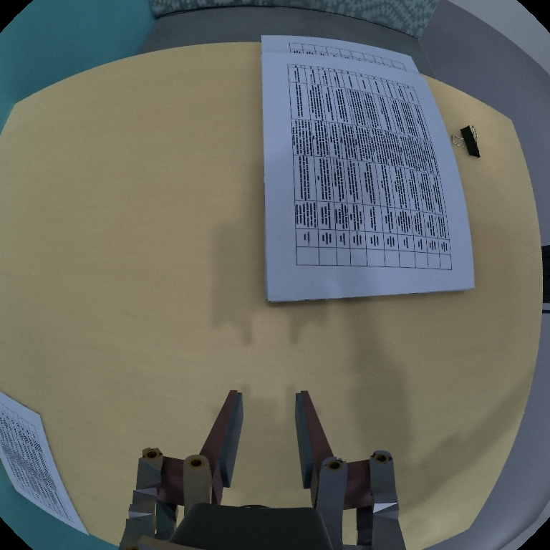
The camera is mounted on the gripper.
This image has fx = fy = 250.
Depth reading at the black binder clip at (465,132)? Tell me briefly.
Approximately 9.2 inches.
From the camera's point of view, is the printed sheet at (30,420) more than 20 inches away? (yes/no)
no
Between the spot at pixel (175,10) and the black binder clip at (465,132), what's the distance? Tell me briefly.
Straight line: 43.4 inches.
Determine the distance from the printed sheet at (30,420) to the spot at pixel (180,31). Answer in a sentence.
It comes to 44.1 inches.
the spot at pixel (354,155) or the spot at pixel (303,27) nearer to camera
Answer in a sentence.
The spot at pixel (354,155) is closer to the camera.
